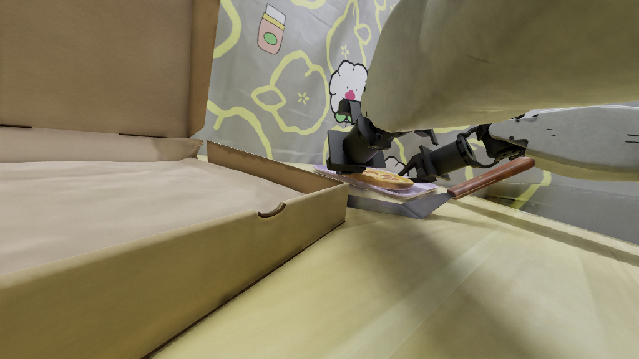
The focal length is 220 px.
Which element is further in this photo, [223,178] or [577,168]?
[577,168]

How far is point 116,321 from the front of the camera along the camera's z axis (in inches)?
2.53

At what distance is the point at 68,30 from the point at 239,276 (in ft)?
0.958

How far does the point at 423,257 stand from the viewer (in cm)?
18.8

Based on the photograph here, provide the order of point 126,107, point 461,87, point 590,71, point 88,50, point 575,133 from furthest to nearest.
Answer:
1. point 575,133
2. point 126,107
3. point 88,50
4. point 461,87
5. point 590,71

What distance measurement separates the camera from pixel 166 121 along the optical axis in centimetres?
30.4

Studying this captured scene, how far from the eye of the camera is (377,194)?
39.6 centimetres

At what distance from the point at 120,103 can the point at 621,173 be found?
2.065 ft

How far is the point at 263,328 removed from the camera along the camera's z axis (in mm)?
92

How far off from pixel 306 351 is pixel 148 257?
66 millimetres

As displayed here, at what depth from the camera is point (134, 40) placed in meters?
0.254

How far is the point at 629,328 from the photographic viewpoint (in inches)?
5.81

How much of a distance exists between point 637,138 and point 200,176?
54.3 centimetres

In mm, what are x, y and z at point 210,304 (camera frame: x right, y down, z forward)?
(-45, 52, 93)

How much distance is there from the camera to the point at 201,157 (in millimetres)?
390

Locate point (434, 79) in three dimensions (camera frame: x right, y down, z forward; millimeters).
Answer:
(63, -55, 122)

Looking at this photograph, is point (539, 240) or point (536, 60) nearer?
point (536, 60)
